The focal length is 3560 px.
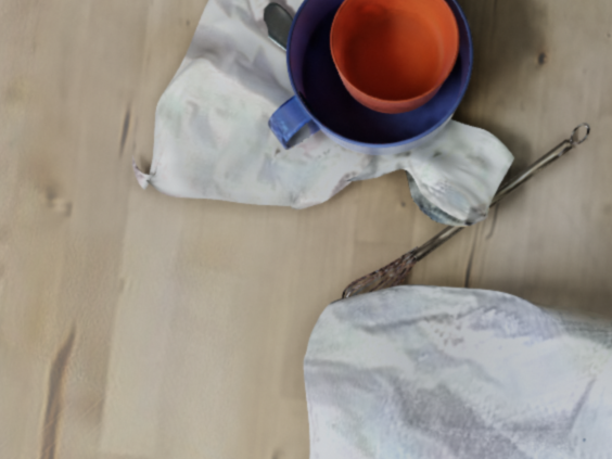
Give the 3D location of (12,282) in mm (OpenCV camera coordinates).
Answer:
(-172, 31, 2090)

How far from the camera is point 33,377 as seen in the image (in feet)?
6.847

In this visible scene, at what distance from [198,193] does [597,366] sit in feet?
0.885

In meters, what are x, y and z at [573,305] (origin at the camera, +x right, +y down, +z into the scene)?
(0.155, 0.044, 2.069)

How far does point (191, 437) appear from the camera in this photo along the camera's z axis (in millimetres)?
2080

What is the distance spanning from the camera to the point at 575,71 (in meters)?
2.074

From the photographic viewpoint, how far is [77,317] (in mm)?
2087

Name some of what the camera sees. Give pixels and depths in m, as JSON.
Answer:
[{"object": "small orange container", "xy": [391, 50], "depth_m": 2.072}, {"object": "thin metal utensil", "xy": [436, 240], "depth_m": 2.070}]

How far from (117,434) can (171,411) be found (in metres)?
0.035

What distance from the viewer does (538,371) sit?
197.0 cm

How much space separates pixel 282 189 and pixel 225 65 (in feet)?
0.260

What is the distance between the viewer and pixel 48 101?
6.866 feet

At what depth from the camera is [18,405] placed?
2087mm

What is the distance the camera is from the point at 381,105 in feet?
6.676

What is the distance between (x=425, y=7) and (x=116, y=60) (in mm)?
187
